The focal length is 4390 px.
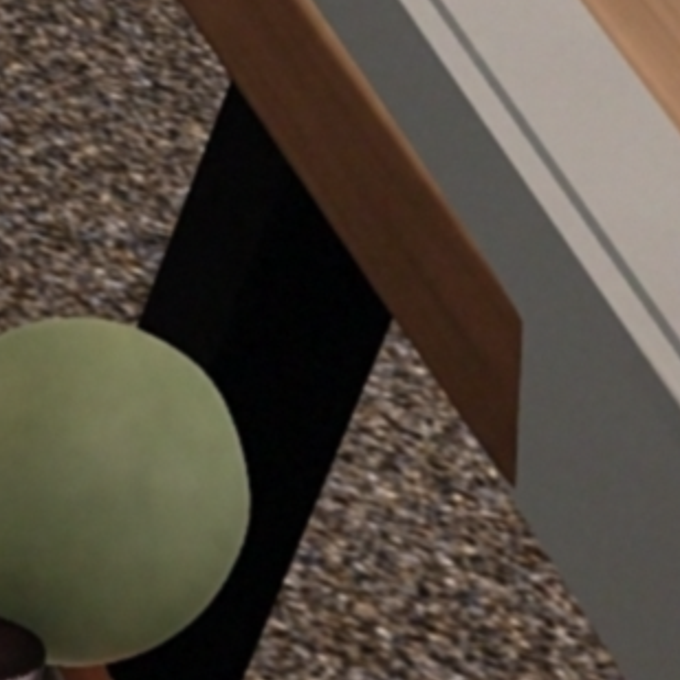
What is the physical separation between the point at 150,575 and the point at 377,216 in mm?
230

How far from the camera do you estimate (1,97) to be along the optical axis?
1.91m

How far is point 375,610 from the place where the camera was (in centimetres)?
165.2

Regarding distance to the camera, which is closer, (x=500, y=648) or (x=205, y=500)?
(x=205, y=500)

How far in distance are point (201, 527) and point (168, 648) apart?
37.2 cm

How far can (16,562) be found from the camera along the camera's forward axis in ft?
1.69

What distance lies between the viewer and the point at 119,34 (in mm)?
2003

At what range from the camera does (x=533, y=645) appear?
1.67 m

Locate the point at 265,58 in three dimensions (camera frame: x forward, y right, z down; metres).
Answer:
(0.782, -0.013, -0.050)

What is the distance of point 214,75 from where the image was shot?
2.00 metres

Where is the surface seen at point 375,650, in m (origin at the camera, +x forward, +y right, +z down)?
(1.628, 0.013, 0.115)

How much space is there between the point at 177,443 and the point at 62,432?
0.046 ft

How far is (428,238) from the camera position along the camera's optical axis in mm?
727

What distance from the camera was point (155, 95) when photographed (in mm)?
1962

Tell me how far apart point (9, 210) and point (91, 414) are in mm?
1312
